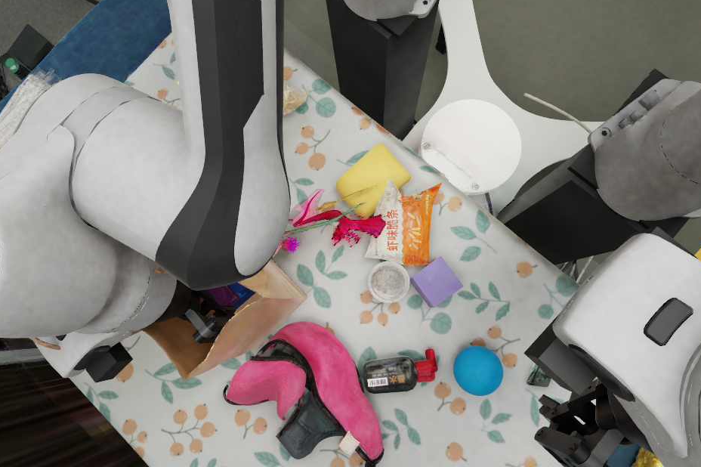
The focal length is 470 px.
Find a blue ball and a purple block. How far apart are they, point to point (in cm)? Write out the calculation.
Blue ball: at (486, 370), depth ≈ 60.4 cm
Purple block: at (441, 282), depth ≈ 64.1 cm
Difference across the image ≈ 11.8 cm
Depth difference = 64.1 - 60.4 = 3.7 cm
Distance = sqrt(difference across the image^2 + depth difference^2) = sqrt(11.8^2 + 3.7^2) = 12.4 cm
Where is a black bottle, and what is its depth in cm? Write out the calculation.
Pixel: (383, 372)
Edge pixels: (364, 378), (416, 371)
Apparent span = sqrt((416 - 364)^2 + (378 - 371)^2) = 52 px
Actual span ≈ 7.2 cm
Distance = focal length * actual span / apparent span = 470 * 7.2 / 52 = 65.1 cm
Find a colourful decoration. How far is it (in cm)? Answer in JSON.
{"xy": [344, 223], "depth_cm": 66.1}
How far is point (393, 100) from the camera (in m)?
1.051
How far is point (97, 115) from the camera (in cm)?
28.1
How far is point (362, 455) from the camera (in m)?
0.616
